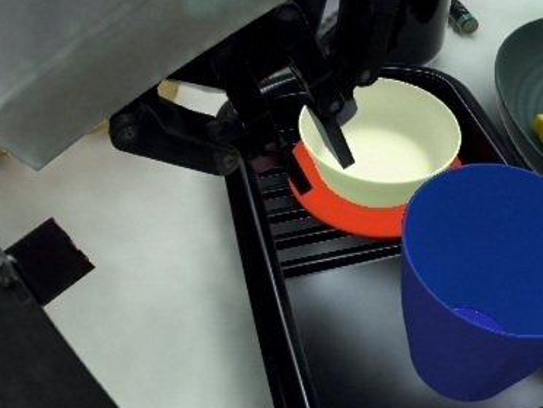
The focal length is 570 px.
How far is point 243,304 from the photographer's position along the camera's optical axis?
0.27 metres

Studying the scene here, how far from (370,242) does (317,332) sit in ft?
0.19

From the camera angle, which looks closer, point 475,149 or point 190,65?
point 190,65

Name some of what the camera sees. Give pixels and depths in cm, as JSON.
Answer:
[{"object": "blue cup", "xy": [479, 244], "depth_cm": 23.2}]

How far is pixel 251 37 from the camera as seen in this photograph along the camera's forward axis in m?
0.20

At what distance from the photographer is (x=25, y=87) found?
87mm

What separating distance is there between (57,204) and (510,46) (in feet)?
1.01

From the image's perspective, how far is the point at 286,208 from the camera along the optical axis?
0.993ft

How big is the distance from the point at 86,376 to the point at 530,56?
0.99 metres

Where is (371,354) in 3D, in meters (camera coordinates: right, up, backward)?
(0.043, -0.066, -0.242)

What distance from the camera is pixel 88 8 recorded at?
0.09m

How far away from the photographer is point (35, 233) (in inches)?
11.93

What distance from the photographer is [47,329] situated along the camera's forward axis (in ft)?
3.74

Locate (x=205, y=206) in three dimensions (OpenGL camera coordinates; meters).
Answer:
(-0.036, -0.001, -0.311)

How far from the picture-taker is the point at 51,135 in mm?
100

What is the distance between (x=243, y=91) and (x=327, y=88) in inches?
1.57
